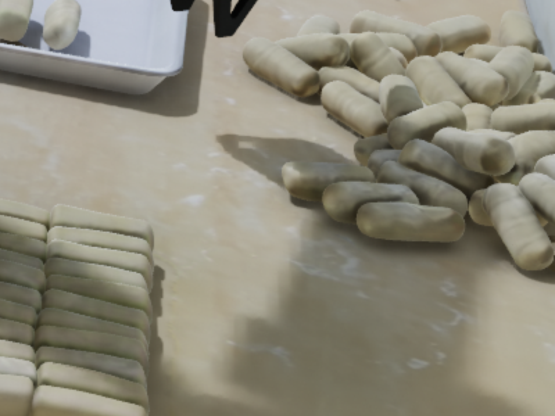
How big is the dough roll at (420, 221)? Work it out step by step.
Actual span ≈ 7.2 cm
Edges: (356, 221), (464, 221)
Span in pixels = 464 − 356 = 108 px
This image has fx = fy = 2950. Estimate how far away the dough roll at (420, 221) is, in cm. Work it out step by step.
Depth = focal length × actual span / span in pixels = 2950 × 7.2 / 108 = 196.7 cm
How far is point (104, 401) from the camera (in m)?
1.589
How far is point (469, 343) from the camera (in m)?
1.798
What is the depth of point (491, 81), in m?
2.079
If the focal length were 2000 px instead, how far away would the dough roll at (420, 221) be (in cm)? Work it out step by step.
Depth = focal length × actual span / span in pixels = 2000 × 7.2 / 108 = 133.3 cm
